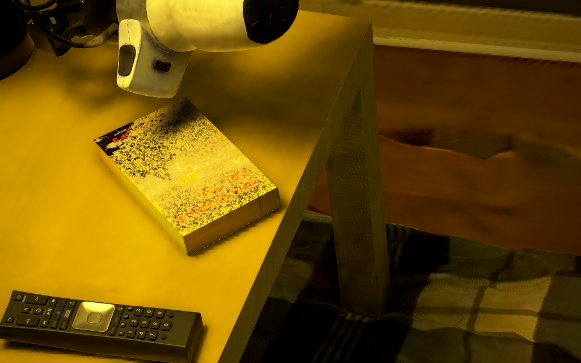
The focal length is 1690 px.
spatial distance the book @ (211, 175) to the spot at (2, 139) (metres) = 0.25
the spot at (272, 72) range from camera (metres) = 1.79
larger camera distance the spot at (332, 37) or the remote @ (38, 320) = spot at (332, 37)
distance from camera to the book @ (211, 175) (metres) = 1.64
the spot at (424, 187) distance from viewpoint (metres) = 3.17
